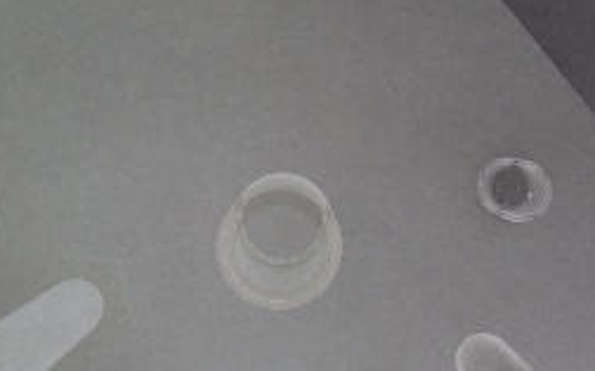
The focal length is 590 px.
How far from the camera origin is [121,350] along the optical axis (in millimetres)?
351

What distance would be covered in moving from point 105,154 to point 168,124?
38mm

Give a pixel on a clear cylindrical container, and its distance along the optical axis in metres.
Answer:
(296, 251), 0.259 metres

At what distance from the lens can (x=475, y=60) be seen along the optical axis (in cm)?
33.3

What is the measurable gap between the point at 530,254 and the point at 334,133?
13.6 centimetres

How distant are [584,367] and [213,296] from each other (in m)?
0.222

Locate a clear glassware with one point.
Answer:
(506, 178)

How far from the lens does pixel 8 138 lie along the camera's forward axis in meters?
0.341

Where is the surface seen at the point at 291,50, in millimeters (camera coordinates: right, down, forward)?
(-3, -77, 334)

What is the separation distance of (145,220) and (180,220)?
19 millimetres

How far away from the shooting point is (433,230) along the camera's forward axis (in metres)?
0.342

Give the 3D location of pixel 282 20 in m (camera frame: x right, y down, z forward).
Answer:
(-0.008, -0.094, 0.333)

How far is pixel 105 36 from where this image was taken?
335 millimetres

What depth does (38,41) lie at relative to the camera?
336mm

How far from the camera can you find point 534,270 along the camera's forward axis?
34.4 centimetres

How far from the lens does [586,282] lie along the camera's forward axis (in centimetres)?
34.4
